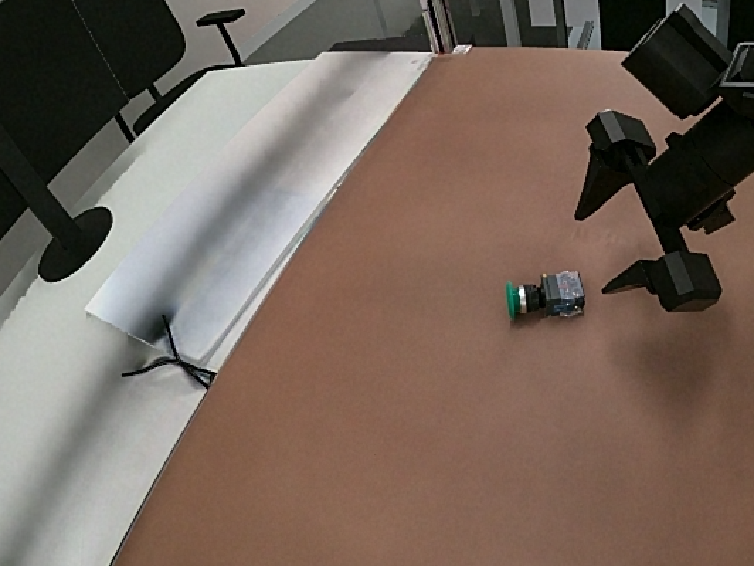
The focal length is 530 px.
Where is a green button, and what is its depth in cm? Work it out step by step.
Pixel: (552, 295)
Opposite edges: (506, 296), (583, 292)
Apparent size = sqrt((583 - 506)**2 + (296 - 292)**2) = 77 px
True size ~ 7.8 cm
Distance from the camera = focal length * true size / apparent size = 530 * 7.8 / 77 = 53.7 cm
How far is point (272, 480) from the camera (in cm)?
48.9
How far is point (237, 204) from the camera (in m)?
0.814
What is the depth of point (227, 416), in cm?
55.0
